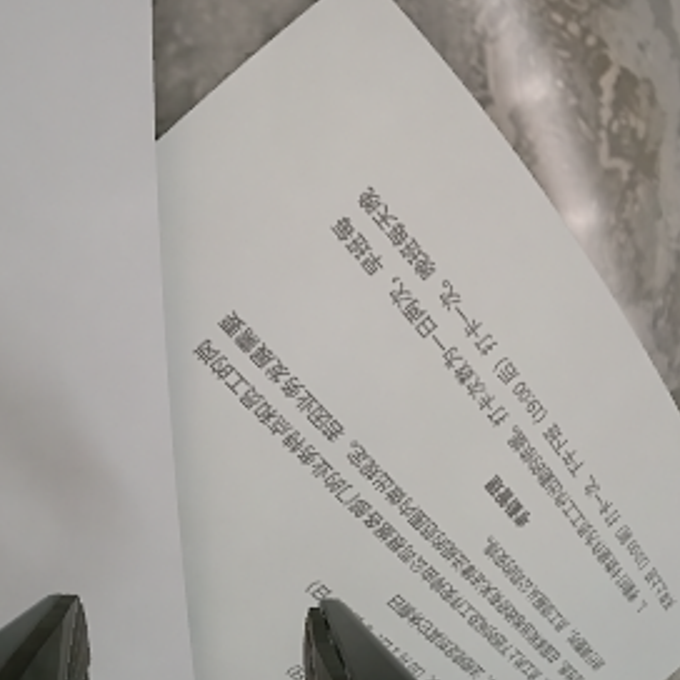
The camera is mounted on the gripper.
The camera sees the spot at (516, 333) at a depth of 13.0 cm.
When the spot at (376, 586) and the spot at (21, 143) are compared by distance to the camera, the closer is the spot at (21, 143).
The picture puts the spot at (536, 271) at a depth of 12.7 cm.
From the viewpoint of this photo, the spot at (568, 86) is 12.1 cm away.
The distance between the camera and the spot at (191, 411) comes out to 12.0 cm.
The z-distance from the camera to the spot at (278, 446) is 12.6 cm.
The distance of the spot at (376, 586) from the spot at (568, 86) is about 11.3 cm.
